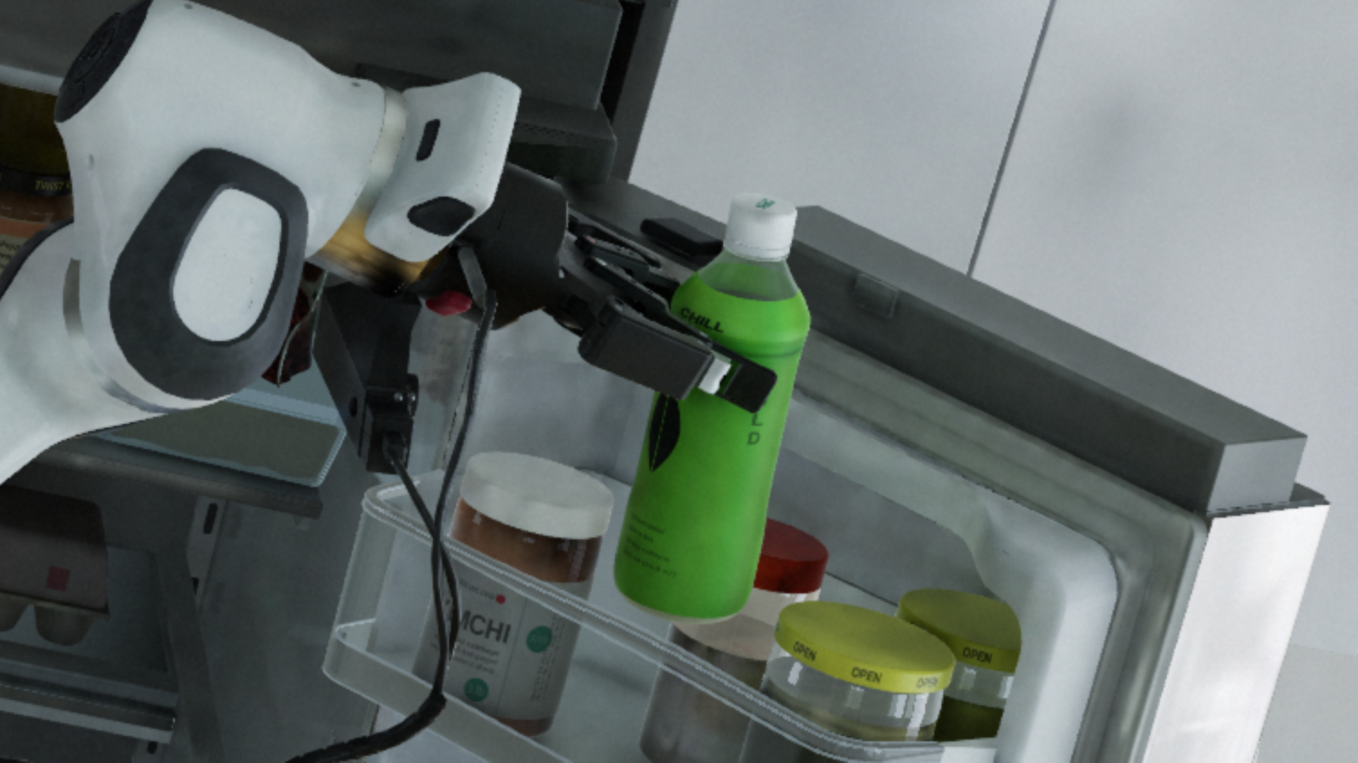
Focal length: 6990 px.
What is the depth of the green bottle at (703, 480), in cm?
332.6
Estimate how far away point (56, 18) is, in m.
3.522
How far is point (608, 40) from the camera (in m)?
3.554
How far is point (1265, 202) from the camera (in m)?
4.100
